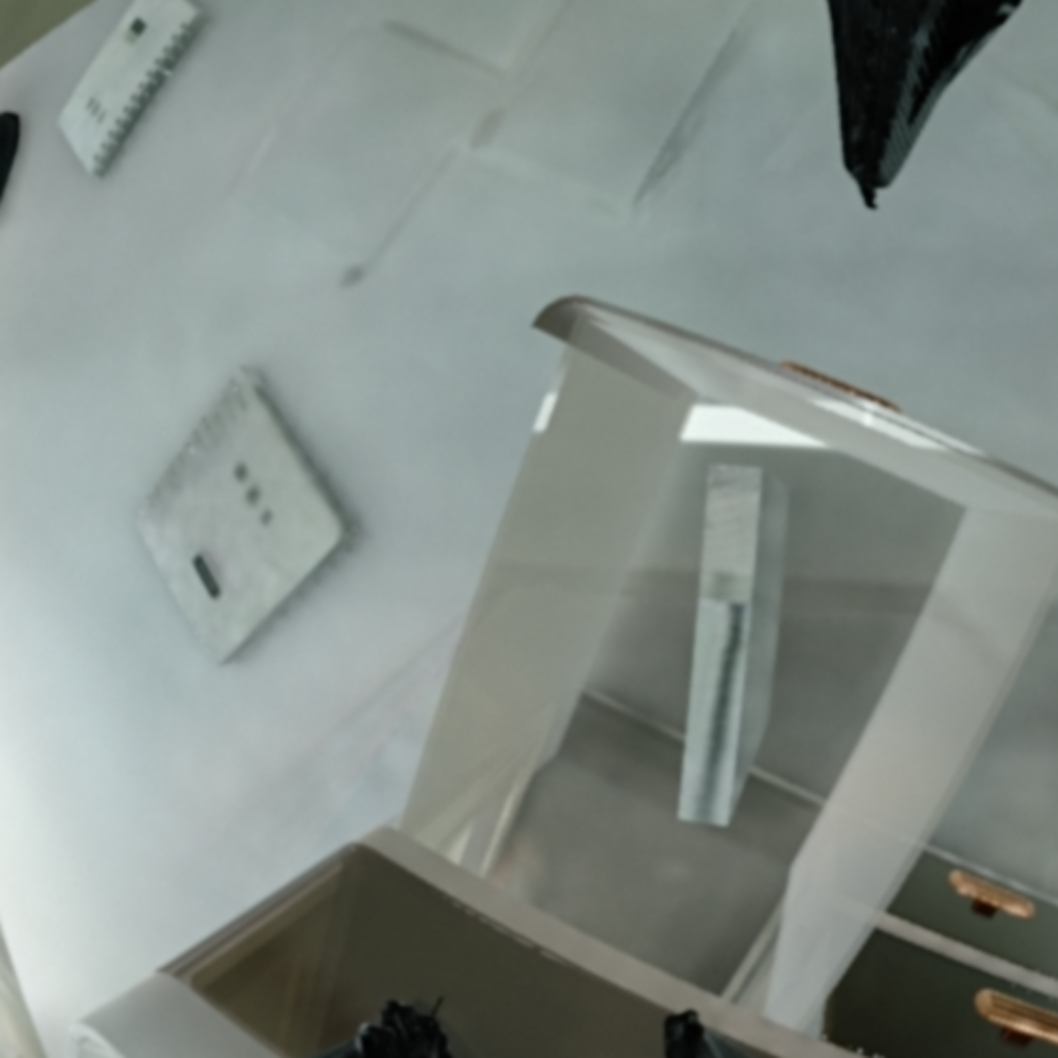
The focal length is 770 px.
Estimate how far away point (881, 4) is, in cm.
10.4
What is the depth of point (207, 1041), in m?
0.088
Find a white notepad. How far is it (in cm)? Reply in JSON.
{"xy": [233, 474], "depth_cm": 31.4}
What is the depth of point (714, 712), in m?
0.163
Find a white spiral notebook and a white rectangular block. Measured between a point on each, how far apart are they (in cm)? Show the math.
White spiral notebook: at (90, 104), depth ≈ 32.7 cm
White rectangular block: at (726, 756), depth ≈ 16.3 cm
Difference across the image ≈ 47.1 cm
Depth difference = 32.7 − 16.3 = 16.4 cm
Straight-line distance = √(difference across the image² + depth difference²) = √(47.1² + 16.4²) = 49.9 cm
